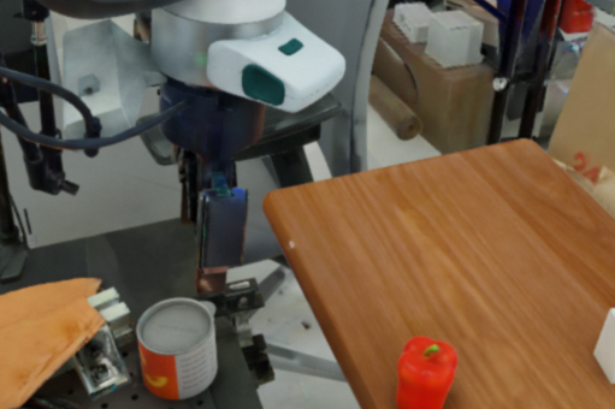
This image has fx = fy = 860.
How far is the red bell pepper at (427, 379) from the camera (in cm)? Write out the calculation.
Physical size ≈ 4.3 cm
Opposite edges: (397, 370), (451, 386)
Apparent size = √((451 − 397)² + (386 − 370)²) = 56 px
Depth = focal length × physical size ÷ apparent size = 860 × 4.3 ÷ 56 = 66.0 cm
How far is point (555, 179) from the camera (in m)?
0.979
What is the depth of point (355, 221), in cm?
90.0
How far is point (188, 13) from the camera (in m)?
0.535
